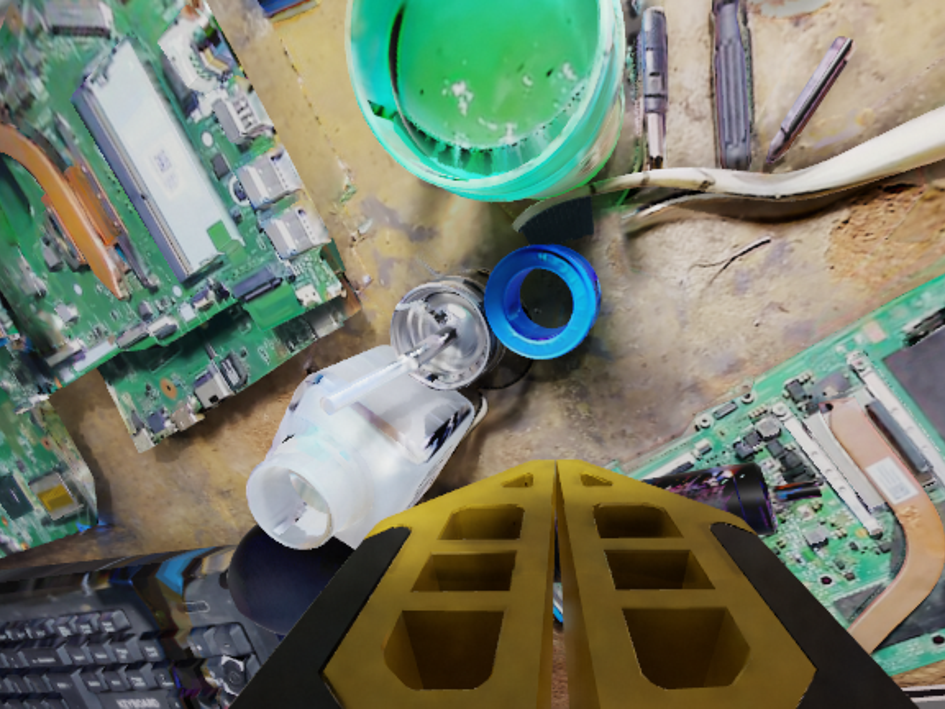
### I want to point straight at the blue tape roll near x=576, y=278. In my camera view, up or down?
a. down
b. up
b

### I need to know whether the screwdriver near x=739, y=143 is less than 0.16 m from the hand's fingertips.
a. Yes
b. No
a

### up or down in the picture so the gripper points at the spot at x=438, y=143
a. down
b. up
b

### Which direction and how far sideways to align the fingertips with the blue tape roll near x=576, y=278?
0.008 m to the right.

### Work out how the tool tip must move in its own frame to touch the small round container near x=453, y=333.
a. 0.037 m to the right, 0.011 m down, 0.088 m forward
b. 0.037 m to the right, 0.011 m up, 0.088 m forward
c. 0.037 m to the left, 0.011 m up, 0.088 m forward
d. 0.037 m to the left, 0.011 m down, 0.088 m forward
d

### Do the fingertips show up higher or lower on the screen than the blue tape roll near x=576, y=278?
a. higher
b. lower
b

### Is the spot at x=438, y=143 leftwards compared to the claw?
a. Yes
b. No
a

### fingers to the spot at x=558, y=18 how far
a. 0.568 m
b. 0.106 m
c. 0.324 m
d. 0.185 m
b

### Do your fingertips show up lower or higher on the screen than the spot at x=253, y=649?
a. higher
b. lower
a

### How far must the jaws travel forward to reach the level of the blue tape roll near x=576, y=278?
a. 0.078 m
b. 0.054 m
a

